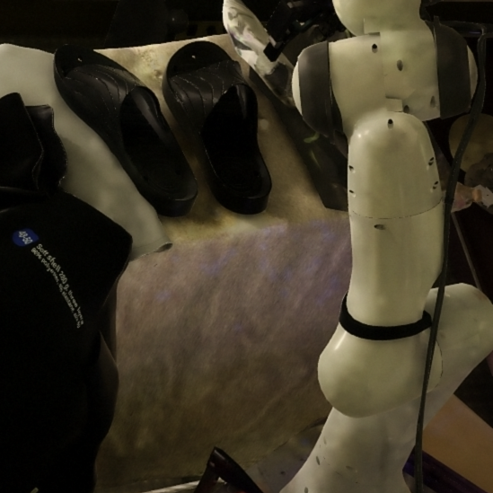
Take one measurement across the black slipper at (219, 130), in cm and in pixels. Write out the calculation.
Physical size ≈ 10.3 cm
Opposite edges: (190, 145), (257, 111)
Size in the image = √((257 - 190)² + (145 - 111)²) = 75 px
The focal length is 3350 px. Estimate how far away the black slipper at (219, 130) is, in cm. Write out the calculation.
Distance from the camera = focal length · physical size / size in the image = 3350 · 10.3 / 75 = 460.1 cm
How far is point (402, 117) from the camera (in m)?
3.898
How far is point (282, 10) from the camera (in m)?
4.453
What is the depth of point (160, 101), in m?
4.541
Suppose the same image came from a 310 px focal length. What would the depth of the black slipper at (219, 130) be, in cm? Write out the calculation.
Distance from the camera = focal length · physical size / size in the image = 310 · 10.3 / 75 = 42.6 cm
